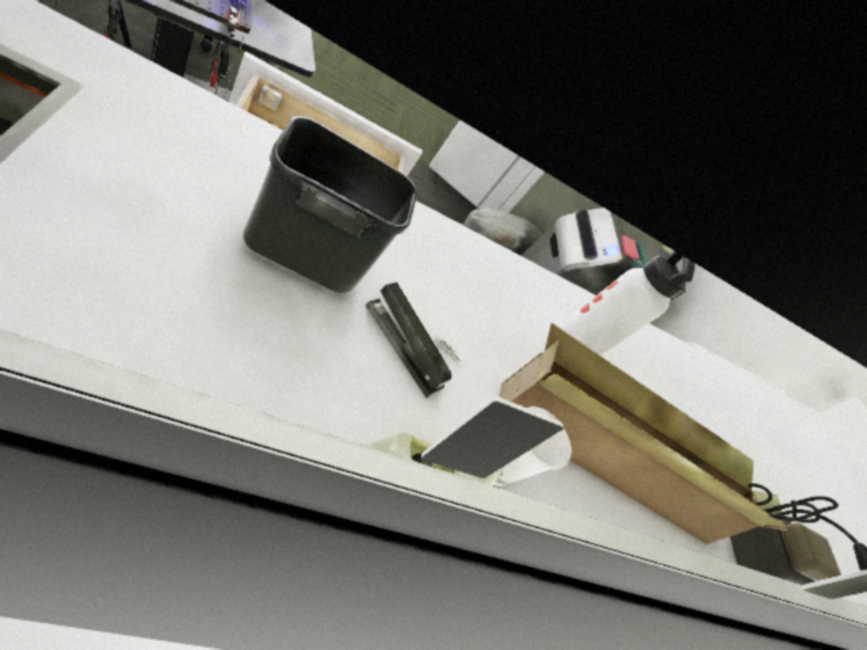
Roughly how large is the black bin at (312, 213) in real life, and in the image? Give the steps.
Actual size ≈ 19.4 cm
Opposite edges: (296, 274), (360, 147)
Apparent size = √((360 − 296)² + (274 − 147)²) = 142 px
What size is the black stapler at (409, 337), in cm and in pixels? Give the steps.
Actual size ≈ 17.0 cm
Opposite edges: (379, 290), (442, 388)
Apparent size = √((442 − 379)² + (388 − 290)²) = 117 px
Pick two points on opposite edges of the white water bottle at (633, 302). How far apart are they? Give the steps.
Actual size ≈ 8.8 cm
Opposite edges: (615, 280), (648, 322)
Apparent size = √((648 − 615)² + (322 − 280)²) = 53 px
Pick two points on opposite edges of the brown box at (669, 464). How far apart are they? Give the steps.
Actual size ≈ 46.0 cm
Opposite edges: (523, 365), (759, 526)
Apparent size = √((759 − 523)² + (526 − 365)²) = 286 px
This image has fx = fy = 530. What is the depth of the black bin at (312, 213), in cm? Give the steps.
Depth = focal length × actual size ÷ apparent size = 530 × 19.4 ÷ 142 = 72.4 cm
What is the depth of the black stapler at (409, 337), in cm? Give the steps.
Depth = focal length × actual size ÷ apparent size = 530 × 17.0 ÷ 117 = 77.0 cm
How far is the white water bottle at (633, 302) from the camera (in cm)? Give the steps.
Depth = focal length × actual size ÷ apparent size = 530 × 8.8 ÷ 53 = 88.0 cm
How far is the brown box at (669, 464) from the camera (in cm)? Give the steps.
Depth = focal length × actual size ÷ apparent size = 530 × 46.0 ÷ 286 = 85.2 cm
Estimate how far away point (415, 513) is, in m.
0.580
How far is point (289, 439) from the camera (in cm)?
50.5
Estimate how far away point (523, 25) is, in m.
0.213
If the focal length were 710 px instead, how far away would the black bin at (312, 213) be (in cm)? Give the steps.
Depth = focal length × actual size ÷ apparent size = 710 × 19.4 ÷ 142 = 97.0 cm
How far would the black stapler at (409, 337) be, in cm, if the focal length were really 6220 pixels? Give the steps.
Depth = focal length × actual size ÷ apparent size = 6220 × 17.0 ÷ 117 = 903.8 cm
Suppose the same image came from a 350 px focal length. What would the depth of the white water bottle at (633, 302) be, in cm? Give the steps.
Depth = focal length × actual size ÷ apparent size = 350 × 8.8 ÷ 53 = 58.1 cm
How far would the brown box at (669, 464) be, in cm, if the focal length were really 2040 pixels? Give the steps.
Depth = focal length × actual size ÷ apparent size = 2040 × 46.0 ÷ 286 = 328.1 cm
